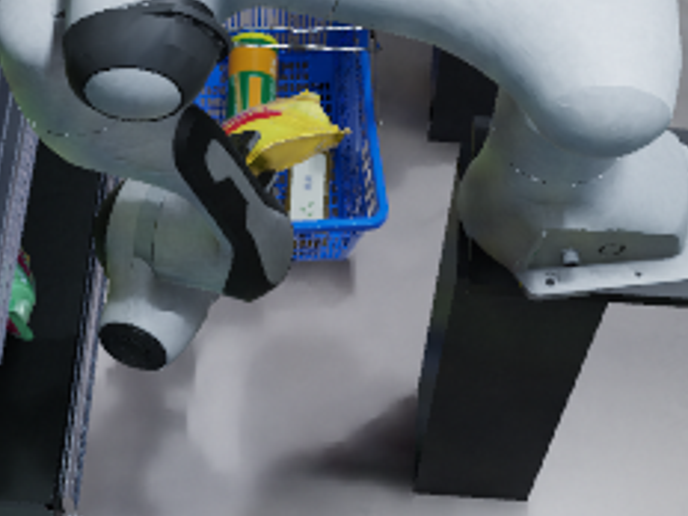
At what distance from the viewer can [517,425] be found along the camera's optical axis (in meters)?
1.810

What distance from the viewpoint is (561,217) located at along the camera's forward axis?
1.387 m

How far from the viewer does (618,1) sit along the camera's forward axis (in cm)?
112.6

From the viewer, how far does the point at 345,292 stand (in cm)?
216.8

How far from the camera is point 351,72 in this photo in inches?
85.68

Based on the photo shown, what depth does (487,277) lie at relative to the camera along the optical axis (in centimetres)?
145.7

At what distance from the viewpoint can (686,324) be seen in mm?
2159

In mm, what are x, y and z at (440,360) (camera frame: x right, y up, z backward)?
(96, -102, -1656)

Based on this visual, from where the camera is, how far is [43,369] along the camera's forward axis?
1893 millimetres
